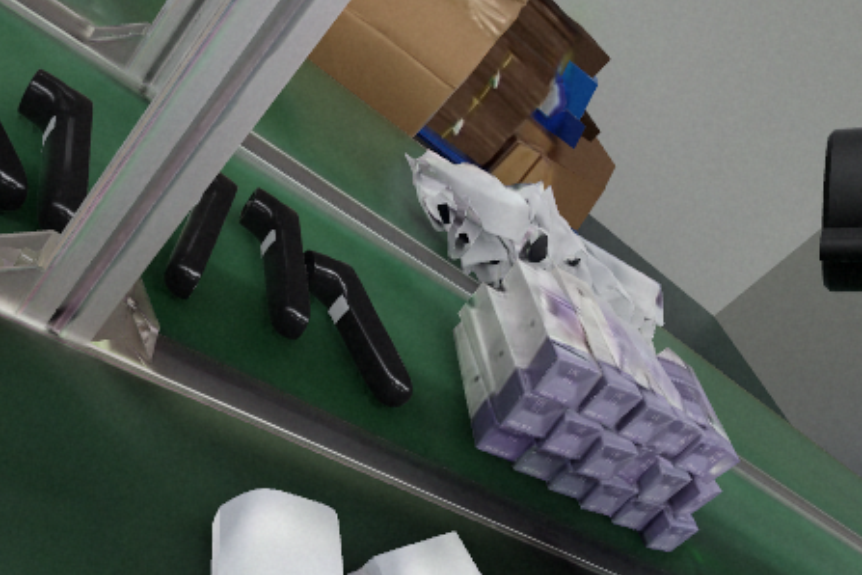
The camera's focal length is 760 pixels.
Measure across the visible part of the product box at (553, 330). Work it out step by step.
Real size ≈ 6.3 cm
Opposite edges: (517, 348), (576, 320)
Size in pixels = √((576 - 517)² + (348 - 320)²) = 65 px
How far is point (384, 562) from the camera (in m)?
0.459
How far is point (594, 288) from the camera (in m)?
1.069
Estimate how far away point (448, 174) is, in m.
0.948
